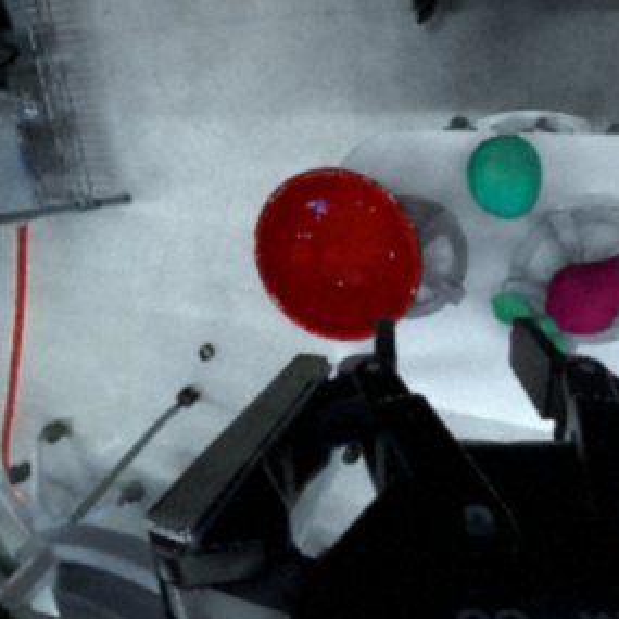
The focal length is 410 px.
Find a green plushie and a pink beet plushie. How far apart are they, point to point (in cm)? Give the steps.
Green plushie: pixel (518, 170), depth ≈ 31.7 cm
Pink beet plushie: pixel (583, 311), depth ≈ 32.2 cm
Offset across the image ≈ 12.2 cm
Depth offset = 32.2 - 31.7 = 0.5 cm
Straight-line distance = sqrt(offset across the image^2 + depth offset^2) = sqrt(12.2^2 + 0.5^2) = 12.2 cm
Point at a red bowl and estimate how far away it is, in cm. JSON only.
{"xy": [368, 270], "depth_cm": 41.1}
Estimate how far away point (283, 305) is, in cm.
39.5
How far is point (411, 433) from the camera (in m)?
0.09
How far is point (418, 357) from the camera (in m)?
0.46
